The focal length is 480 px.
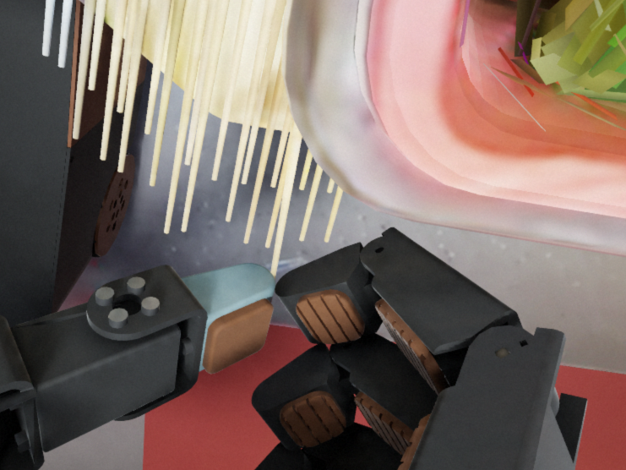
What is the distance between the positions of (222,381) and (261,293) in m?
0.896

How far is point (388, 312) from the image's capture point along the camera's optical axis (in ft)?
0.357

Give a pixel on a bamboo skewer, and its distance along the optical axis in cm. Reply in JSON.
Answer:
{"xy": [287, 188], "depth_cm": 11.8}

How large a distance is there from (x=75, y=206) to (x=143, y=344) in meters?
0.414

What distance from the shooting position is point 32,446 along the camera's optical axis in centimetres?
10.0

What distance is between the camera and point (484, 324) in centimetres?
9.2

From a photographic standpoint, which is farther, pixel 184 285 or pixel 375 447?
pixel 375 447

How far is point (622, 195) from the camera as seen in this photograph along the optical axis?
62 millimetres

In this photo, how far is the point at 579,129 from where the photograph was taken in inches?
2.37

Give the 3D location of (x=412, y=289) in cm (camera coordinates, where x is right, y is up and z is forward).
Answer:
(2.2, -1.2, 10.8)

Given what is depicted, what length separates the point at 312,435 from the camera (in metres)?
0.140

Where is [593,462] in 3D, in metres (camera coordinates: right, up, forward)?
(0.632, -0.511, 1.123)

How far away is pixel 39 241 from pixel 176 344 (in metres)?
0.408

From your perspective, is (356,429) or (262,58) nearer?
(262,58)

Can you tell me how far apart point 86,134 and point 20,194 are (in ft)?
0.252

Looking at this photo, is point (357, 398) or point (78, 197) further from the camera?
point (78, 197)

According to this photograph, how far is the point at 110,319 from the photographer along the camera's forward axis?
0.099 meters

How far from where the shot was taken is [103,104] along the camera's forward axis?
1.492 ft
